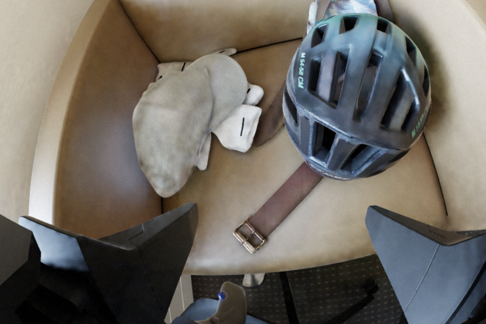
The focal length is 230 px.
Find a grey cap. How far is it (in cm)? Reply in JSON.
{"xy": [197, 94], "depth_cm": 38.1}
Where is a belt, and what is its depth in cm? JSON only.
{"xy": [260, 222], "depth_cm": 35.6}
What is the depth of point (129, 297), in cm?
4.7
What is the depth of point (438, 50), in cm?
27.8
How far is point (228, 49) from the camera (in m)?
0.531
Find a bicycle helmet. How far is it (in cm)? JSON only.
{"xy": [396, 127], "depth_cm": 23.2}
